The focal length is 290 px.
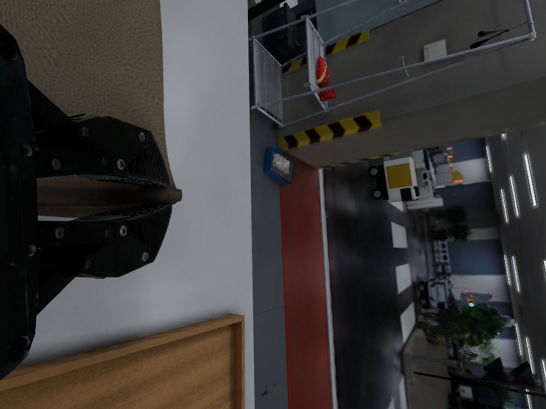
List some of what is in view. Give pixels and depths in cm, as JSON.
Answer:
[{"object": "wooden tray wall", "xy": [57, 368], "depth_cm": 26.3}, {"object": "rack", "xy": [268, 104], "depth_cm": 197.6}, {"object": "blue bin", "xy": [273, 174], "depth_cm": 218.4}]

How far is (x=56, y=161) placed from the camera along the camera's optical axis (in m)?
0.092

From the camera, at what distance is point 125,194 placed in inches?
7.30

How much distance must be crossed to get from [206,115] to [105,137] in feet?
1.364

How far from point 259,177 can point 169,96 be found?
1.657 meters

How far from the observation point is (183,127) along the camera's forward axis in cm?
46.3

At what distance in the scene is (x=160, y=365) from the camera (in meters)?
0.371

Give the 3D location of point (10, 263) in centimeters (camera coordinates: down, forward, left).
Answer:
(1.3, 6.4, 5.9)

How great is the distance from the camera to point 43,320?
0.279 m

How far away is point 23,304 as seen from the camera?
0.067m

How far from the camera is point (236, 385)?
18.72 inches

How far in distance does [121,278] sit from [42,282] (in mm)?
285

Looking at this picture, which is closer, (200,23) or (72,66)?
(72,66)

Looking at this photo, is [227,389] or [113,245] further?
[227,389]

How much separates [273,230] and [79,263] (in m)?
2.080

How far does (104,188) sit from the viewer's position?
185mm

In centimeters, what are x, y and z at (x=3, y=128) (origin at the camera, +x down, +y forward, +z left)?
(-1.7, 6.3, 6.0)
